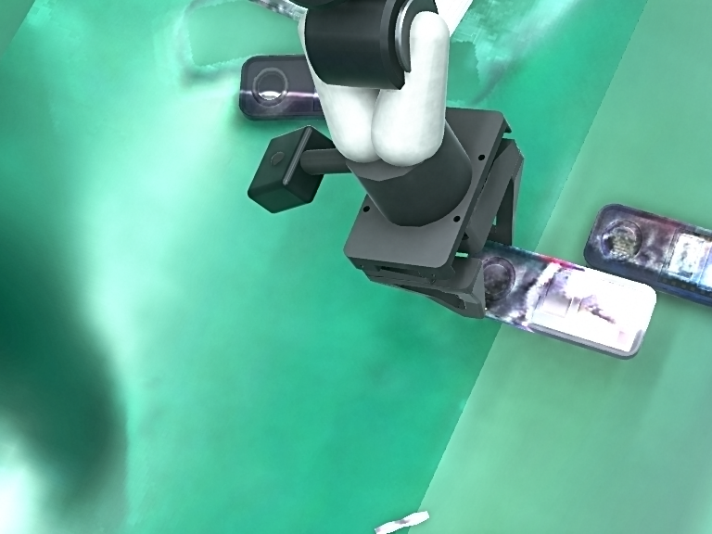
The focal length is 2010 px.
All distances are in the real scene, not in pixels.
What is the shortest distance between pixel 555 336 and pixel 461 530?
0.125 meters

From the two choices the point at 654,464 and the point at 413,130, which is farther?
the point at 654,464

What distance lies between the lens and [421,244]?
3.531 feet

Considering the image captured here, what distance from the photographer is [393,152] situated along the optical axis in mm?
1039

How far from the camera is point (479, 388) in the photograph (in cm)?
119.7

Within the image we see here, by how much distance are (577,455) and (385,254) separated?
0.186 metres

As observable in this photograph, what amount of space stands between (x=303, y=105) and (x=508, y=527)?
1.020 feet

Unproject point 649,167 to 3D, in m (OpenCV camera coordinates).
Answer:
(0.183, -0.062, 1.251)

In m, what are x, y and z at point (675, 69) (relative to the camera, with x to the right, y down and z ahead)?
(0.204, -0.126, 1.280)

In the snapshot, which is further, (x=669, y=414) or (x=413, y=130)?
(x=669, y=414)

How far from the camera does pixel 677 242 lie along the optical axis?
1216 millimetres

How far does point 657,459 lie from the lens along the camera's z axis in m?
1.165

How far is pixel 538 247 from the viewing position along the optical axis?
4.050ft

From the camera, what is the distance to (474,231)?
1082mm

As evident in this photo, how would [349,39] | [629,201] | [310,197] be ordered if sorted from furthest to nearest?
[629,201] > [310,197] > [349,39]

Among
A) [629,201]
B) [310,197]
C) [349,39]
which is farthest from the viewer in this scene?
[629,201]

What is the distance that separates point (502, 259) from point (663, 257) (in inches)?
4.24

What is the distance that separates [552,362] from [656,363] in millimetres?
62

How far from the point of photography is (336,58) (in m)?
1.020

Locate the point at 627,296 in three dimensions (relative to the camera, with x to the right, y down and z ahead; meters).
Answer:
(0.156, 0.017, 1.158)

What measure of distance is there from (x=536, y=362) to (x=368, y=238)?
0.164 meters

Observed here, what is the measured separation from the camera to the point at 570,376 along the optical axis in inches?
47.02

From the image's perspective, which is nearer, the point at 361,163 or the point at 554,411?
the point at 361,163
